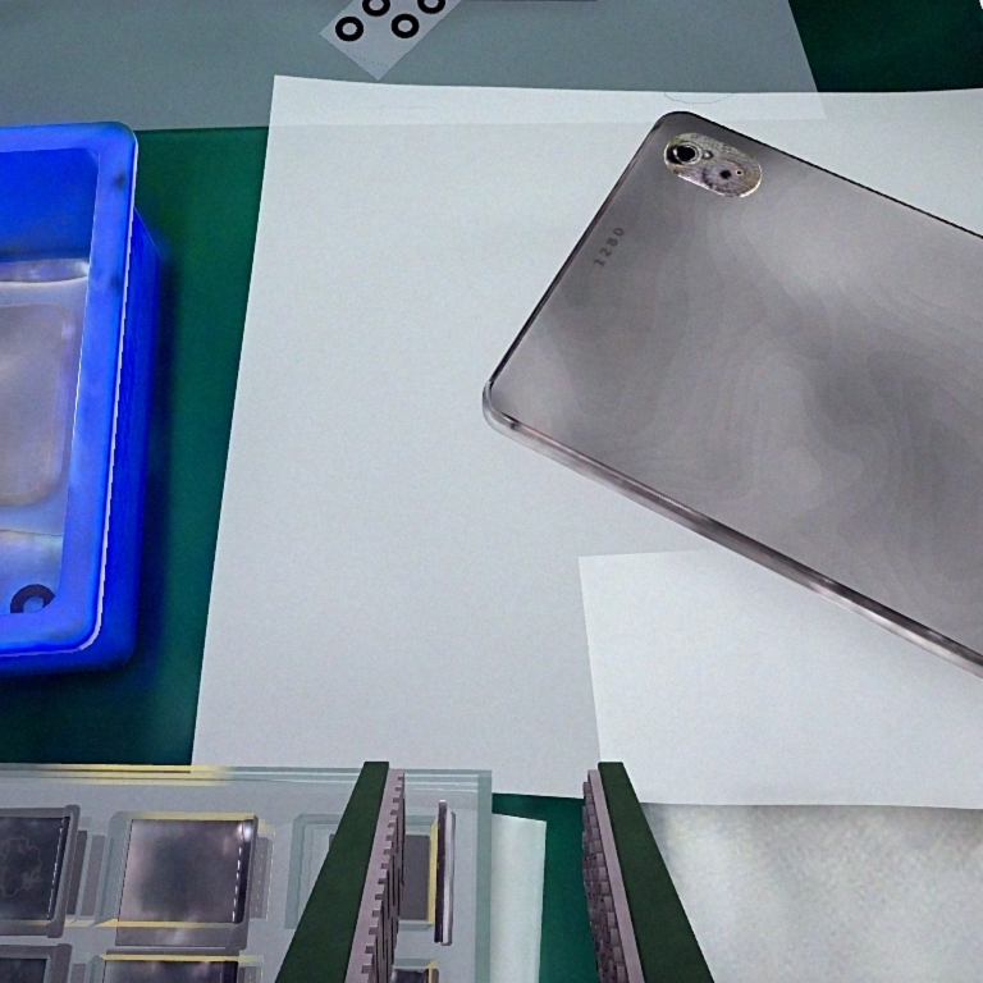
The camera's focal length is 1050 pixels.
How far is the blue bin at <49, 201> beyond where the jaws currently end, along the gripper axis in meters? A rough figure will do. Just the number. 0.14
side-to-side offset of the gray tablet at <769, 384> from fingertips
[meters] A rough figure will do. right by 0.08
Tell me the sideways offset of pixel <248, 187> relative to the end effector. [meters] A rough figure will do. left by 0.08
Distance from the jaw tips to pixel <248, 187> along the approach axis in meters? A rough figure will do. Just the number. 0.18
